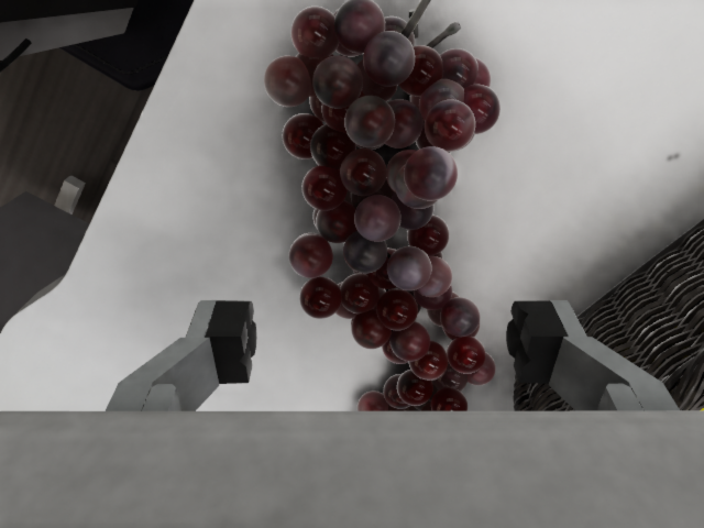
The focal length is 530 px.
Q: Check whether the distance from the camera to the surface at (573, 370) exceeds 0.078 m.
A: Yes.
